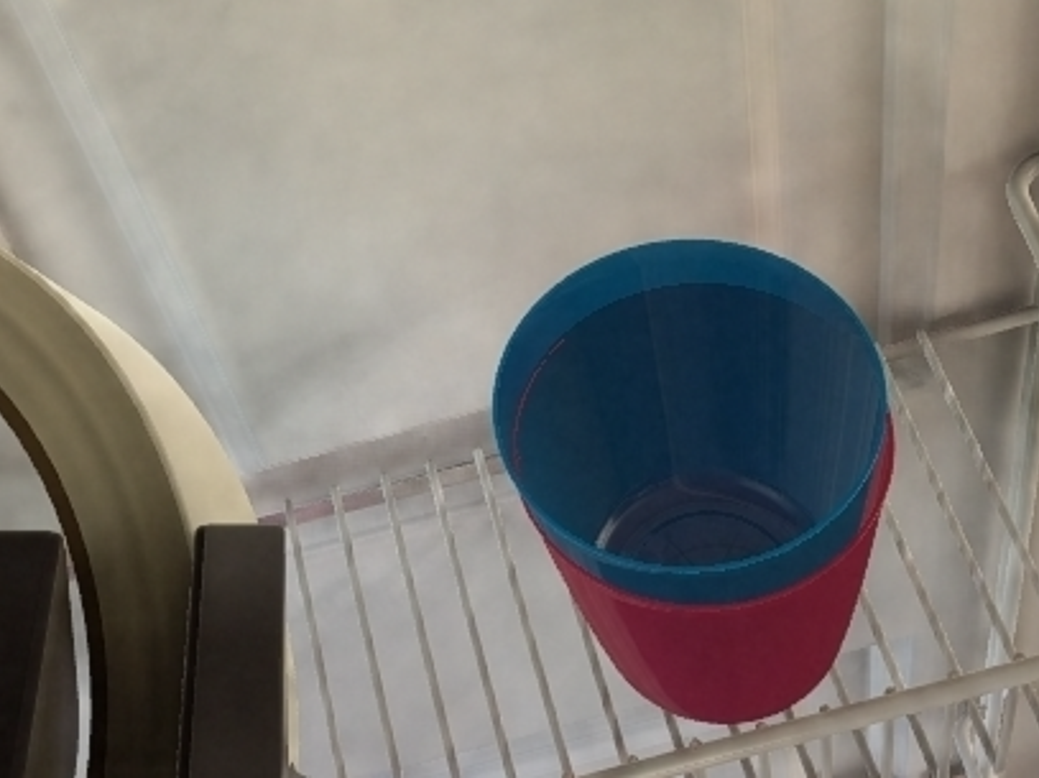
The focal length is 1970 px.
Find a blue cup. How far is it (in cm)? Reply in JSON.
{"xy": [764, 389], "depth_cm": 44.0}
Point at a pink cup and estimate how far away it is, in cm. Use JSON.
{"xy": [687, 649], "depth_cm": 40.1}
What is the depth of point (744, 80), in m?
0.429
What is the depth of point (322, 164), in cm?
42.6
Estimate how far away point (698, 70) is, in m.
0.423
